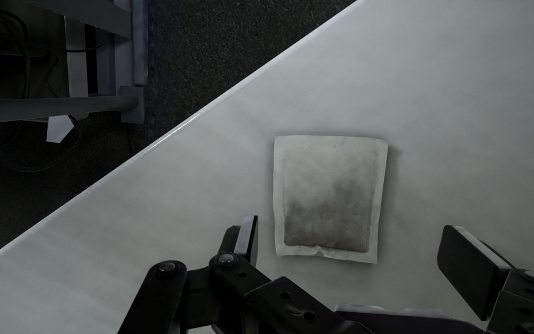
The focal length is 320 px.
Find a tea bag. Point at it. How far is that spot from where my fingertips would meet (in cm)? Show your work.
Where the fingertips would meet: pixel (342, 226), depth ≈ 16.4 cm
Tea bag: pixel (315, 221), depth ≈ 19.3 cm
Ahead = object depth − fingertip depth = 19.3 − 16.4 = 2.9 cm
Right of the fingertips ≈ -0.9 cm
Down from the fingertips ≈ 0.3 cm
Total distance = √(ahead² + right² + down²) = √(2.9² + (-0.9)² + 0.3²) = 3.1 cm
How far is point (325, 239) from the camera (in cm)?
19.6
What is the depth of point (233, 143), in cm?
19.2
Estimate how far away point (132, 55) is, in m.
1.00
